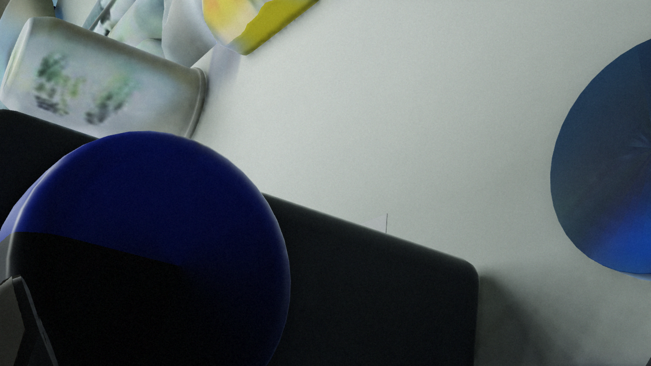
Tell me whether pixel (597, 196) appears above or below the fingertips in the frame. Above.
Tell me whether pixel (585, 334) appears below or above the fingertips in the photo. Below.
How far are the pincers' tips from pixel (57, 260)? 0.065 m.
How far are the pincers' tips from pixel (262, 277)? 0.054 m.
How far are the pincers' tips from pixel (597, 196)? 0.117 m.
